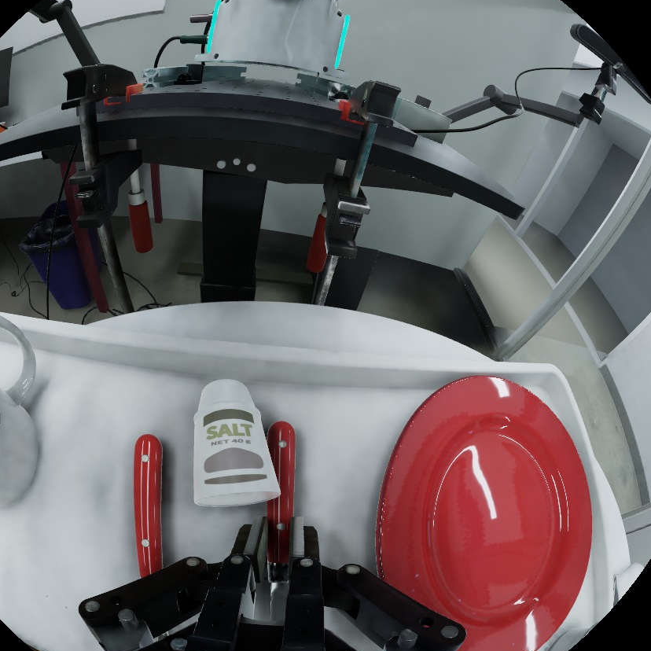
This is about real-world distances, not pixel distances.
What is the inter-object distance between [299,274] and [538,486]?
4.057 ft

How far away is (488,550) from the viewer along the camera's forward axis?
0.146m

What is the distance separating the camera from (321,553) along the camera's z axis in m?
0.134

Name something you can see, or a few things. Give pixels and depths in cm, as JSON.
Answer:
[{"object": "white mug", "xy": [1, 460], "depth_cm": 7.0}, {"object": "red handled utensil", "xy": [151, 521], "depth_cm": 10.9}, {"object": "small white container", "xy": [227, 446], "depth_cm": 12.4}, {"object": "red plate", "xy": [460, 500], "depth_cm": 17.2}]

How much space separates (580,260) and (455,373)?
129.9 centimetres

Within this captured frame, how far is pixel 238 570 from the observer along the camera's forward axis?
0.081 m

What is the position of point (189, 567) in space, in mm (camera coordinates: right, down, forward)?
(-52, 98, 77)

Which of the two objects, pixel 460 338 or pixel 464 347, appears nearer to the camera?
pixel 464 347

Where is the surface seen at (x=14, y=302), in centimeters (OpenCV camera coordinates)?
(-151.2, -12.3, 81.0)

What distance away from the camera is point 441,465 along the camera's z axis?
0.187 metres

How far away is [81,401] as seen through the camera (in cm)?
14.3

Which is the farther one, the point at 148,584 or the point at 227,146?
the point at 227,146

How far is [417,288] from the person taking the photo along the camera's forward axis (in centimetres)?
163.7

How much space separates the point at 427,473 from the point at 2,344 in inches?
14.11

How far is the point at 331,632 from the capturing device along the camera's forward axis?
55 millimetres

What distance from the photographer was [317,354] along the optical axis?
0.640 ft

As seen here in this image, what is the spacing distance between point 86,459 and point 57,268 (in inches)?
42.95
